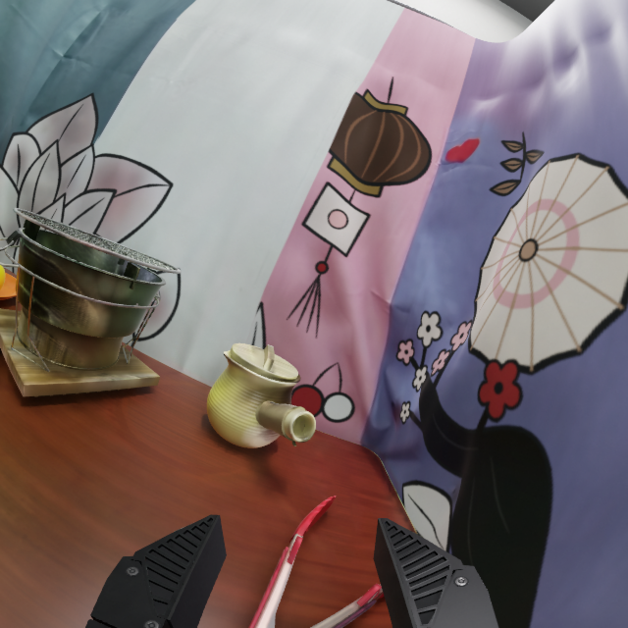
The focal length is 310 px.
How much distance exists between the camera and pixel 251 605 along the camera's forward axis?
0.150 meters

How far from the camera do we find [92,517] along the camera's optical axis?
0.159 metres

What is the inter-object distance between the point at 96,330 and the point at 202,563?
0.301 metres

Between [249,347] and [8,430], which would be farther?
[249,347]

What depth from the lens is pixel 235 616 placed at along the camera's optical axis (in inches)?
5.32

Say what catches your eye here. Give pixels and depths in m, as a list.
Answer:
- beige teapot (261,421): 0.351 m
- round metal container (95,318): 0.288 m
- round wire grill (37,216): 0.314 m
- wooden board (43,382): 0.235 m

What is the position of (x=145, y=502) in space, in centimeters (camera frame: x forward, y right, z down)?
(20.7, -14.6, 16.4)

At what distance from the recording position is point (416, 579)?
0.250 feet

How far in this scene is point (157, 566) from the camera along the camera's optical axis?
78 millimetres

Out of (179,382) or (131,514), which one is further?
(179,382)

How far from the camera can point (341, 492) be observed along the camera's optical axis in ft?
1.197

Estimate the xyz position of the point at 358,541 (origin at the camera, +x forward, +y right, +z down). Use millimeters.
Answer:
(270, 48, 244)

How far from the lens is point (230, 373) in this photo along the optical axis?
0.379m

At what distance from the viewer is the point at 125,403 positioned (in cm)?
34.0

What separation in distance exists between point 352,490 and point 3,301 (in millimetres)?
675

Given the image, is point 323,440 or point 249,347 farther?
point 323,440

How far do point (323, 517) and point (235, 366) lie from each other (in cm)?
20.6

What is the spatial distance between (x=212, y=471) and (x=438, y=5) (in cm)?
181.2
